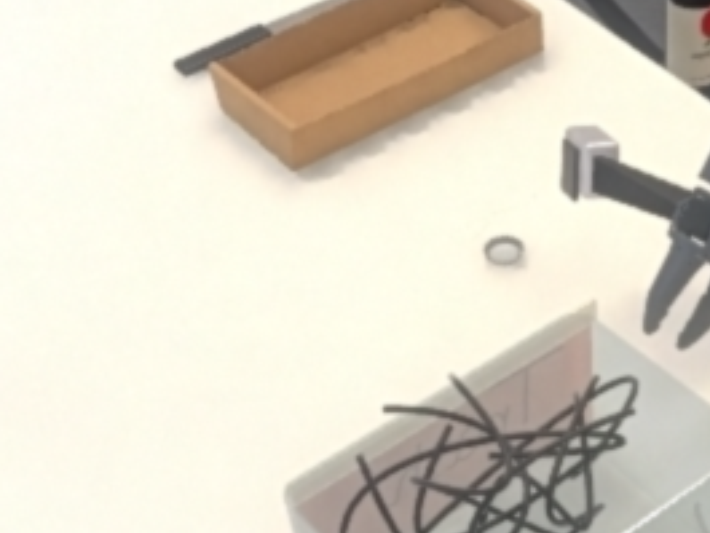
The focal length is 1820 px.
* **farther from lens, pixel column 285, row 266 or the brown box near column 464, row 28:** brown box near column 464, row 28
* **farther from lens, pixel column 178, row 520 or pixel column 12, row 113:** pixel column 12, row 113
* **farther from lens, pixel column 604, row 68 or pixel column 73, row 381:** pixel column 604, row 68
* **pixel column 365, row 129 depth estimate (meters):** 1.46
* **measured distance the brown box near column 464, row 28 to pixel column 12, row 113 (meters):** 0.39
* **pixel column 132, row 1 camera distance (meters):** 1.67
